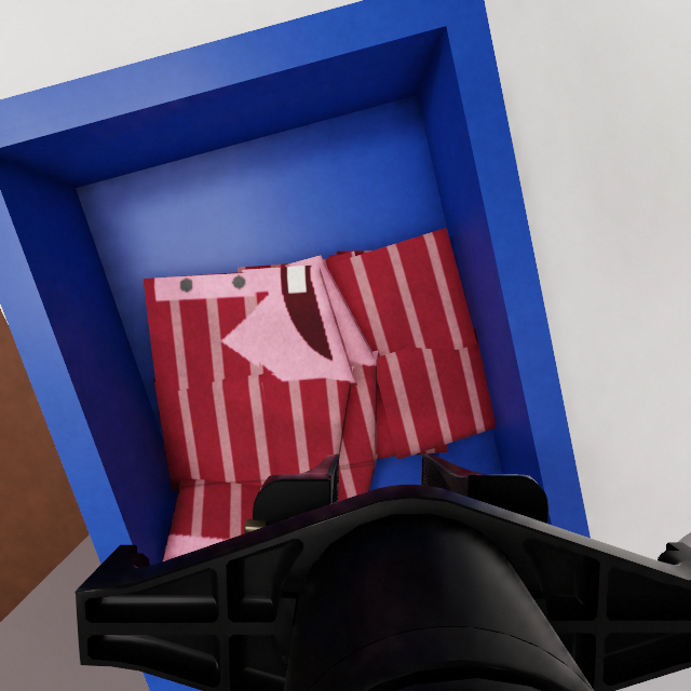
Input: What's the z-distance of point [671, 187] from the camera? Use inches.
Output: 11.6 inches.
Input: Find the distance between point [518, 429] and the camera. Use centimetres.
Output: 25.4 centimetres.
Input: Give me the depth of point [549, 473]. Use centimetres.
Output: 23.8 centimetres.
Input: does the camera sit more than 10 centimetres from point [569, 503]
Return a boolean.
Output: True
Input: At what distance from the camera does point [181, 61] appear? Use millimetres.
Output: 202 millimetres.
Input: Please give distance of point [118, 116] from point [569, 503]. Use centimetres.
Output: 33.4 centimetres.
